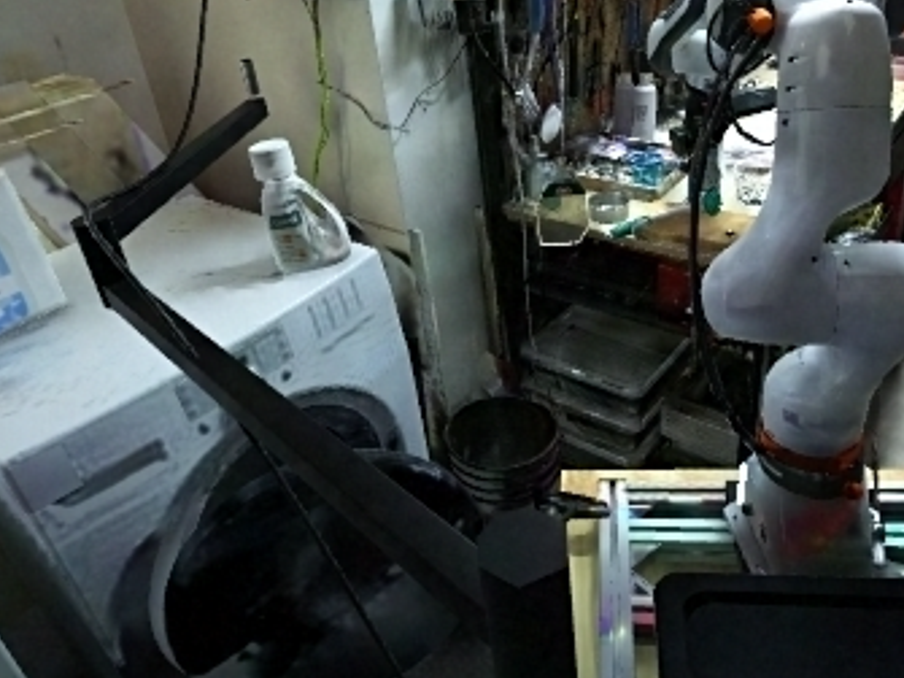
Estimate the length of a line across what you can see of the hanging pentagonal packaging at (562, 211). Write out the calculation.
Real size ~ 16.1 cm
Edges: (562, 165), (562, 245)
Size in pixels = 245 - 165 = 80 px
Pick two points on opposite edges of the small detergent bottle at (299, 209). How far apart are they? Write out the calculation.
Real size ~ 23.5 cm
Edges: (276, 140), (319, 269)
Size in pixels = sqrt((319 - 276)**2 + (269 - 140)**2) = 136 px
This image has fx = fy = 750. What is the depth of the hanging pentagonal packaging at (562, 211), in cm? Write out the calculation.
Depth = focal length * real size / size in pixels = 750 * 16.1 / 80 = 150.9 cm
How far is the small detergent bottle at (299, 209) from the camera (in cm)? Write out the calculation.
Depth = focal length * real size / size in pixels = 750 * 23.5 / 136 = 129.6 cm
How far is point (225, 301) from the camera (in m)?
1.298
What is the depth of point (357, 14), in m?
1.333
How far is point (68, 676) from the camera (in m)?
1.788
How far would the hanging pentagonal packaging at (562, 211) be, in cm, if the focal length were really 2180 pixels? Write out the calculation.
Depth = focal length * real size / size in pixels = 2180 * 16.1 / 80 = 438.7 cm
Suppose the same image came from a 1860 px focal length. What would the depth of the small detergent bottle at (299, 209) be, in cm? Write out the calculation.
Depth = focal length * real size / size in pixels = 1860 * 23.5 / 136 = 321.4 cm
